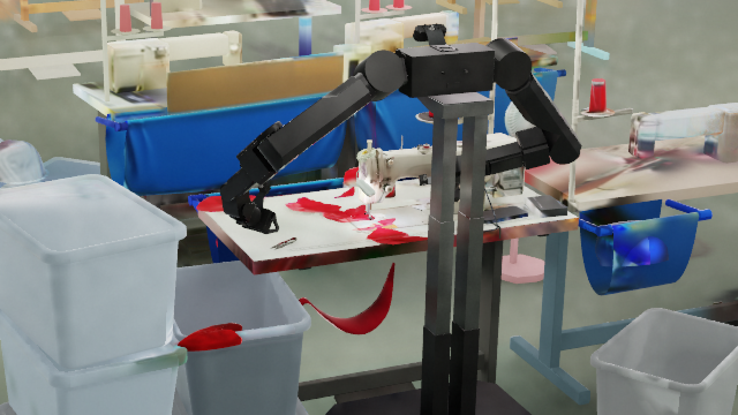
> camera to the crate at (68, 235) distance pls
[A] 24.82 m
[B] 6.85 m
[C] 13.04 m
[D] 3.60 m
[D]
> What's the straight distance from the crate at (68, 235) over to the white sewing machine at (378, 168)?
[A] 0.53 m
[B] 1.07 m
[B]
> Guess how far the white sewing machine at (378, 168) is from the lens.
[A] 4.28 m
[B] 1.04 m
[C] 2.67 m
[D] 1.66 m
[A]
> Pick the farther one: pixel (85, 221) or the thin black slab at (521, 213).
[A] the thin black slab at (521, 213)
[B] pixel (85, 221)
[A]
